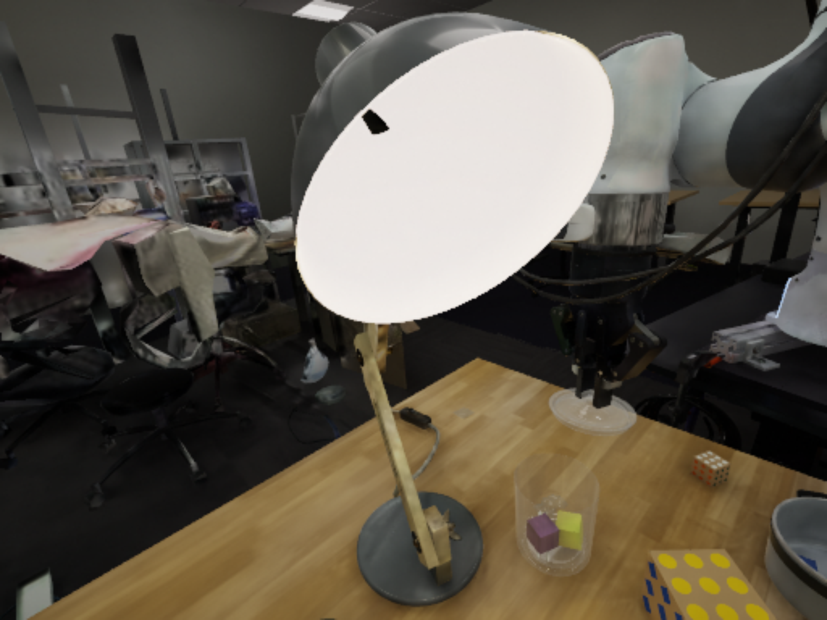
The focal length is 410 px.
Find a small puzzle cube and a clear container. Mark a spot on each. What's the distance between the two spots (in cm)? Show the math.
Small puzzle cube: pixel (716, 472), depth: about 52.4 cm
Clear container: pixel (543, 533), depth: about 41.9 cm
Offset in the image plane: about 25.7 cm
Depth offset = 52.4 - 41.9 = 10.5 cm
Total distance = sqrt(offset in the image plane^2 + depth offset^2) = sqrt(25.7^2 + 10.5^2) = 27.8 cm
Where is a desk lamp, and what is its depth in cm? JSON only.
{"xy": [464, 173], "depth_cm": 26.2}
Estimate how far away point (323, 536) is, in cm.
51.2
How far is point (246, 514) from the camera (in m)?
0.556
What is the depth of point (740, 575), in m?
0.357
